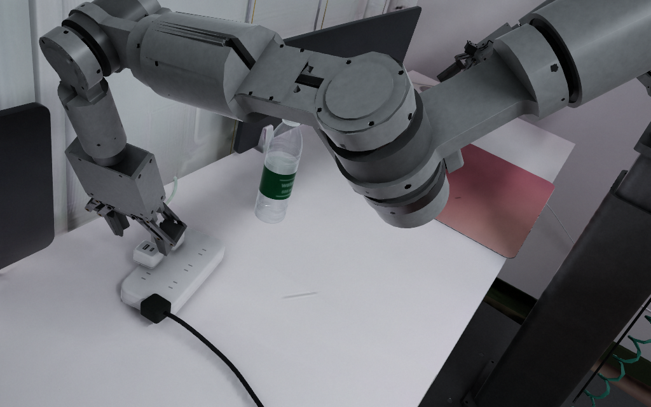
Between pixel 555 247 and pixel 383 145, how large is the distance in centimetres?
188.5

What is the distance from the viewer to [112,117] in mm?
556

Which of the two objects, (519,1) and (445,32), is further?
(445,32)

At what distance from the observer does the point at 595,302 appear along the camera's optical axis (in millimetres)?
965

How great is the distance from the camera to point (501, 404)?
1160 millimetres

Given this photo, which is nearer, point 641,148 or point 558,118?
point 641,148

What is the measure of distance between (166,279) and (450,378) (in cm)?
74.4

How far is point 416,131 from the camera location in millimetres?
358

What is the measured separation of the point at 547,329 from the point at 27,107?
0.935m

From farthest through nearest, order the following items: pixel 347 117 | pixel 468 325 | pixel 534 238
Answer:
pixel 534 238
pixel 468 325
pixel 347 117

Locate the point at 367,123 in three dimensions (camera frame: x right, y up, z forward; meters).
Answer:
(0.026, 0.049, 0.337)

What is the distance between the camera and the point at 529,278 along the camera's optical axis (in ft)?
7.024

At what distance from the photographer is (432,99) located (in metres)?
0.401

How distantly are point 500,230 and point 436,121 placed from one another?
88.4 centimetres

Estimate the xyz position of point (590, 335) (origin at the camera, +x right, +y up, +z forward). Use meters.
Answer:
(0.477, -0.238, 0.992)

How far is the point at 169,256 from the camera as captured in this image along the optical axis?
85.5 cm

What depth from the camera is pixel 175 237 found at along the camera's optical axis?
0.728 metres
